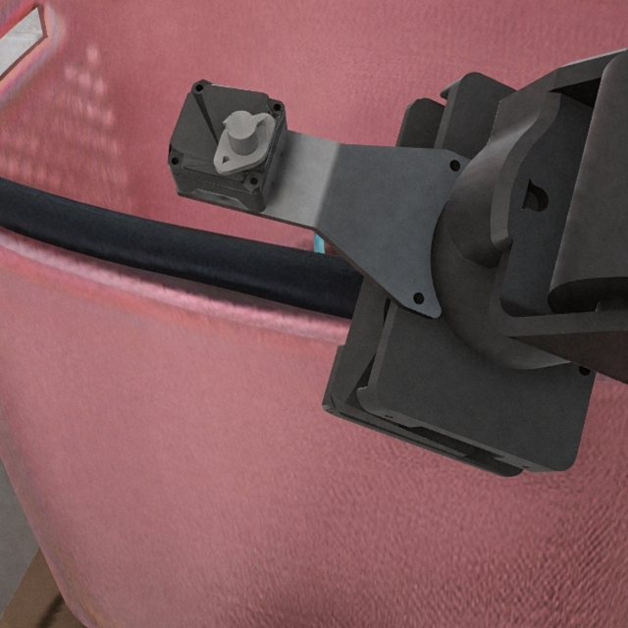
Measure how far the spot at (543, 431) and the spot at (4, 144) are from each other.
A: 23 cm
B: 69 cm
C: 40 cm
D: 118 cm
C
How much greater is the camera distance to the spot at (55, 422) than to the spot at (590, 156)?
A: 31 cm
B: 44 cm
A
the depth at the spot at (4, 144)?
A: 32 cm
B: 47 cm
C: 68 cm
C
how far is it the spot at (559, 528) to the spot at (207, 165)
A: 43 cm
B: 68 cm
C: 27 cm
C
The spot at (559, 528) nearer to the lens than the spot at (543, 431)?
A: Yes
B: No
B
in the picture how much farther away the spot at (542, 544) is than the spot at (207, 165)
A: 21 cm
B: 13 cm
A
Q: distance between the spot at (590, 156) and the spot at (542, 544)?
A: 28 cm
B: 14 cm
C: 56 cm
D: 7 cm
A
